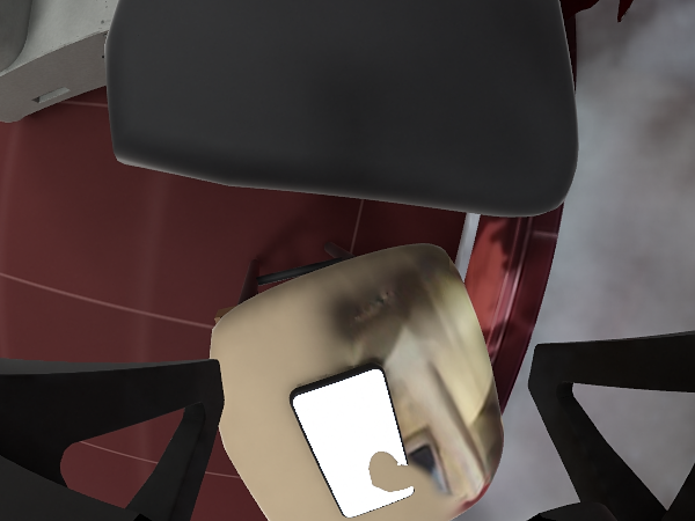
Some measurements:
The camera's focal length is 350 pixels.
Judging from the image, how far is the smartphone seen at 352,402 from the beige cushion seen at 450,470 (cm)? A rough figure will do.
15
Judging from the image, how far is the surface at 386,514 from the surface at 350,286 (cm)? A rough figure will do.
24
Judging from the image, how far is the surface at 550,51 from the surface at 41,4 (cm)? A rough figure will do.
67
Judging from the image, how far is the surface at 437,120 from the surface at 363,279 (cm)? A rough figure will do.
13
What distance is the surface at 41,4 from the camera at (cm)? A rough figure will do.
27
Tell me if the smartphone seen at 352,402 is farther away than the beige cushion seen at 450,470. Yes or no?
no
